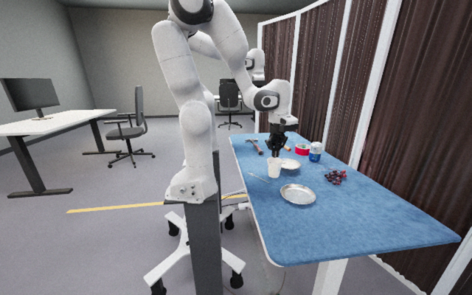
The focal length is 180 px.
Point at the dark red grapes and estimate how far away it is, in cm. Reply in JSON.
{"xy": [343, 175], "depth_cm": 84.4}
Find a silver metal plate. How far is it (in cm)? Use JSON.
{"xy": [293, 193], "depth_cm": 75.3}
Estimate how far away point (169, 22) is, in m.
0.526
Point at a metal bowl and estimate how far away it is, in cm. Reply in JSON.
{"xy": [284, 159], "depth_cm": 99.8}
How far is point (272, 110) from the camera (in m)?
0.752
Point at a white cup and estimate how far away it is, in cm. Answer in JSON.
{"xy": [276, 166], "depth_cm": 84.3}
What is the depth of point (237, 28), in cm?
57.9
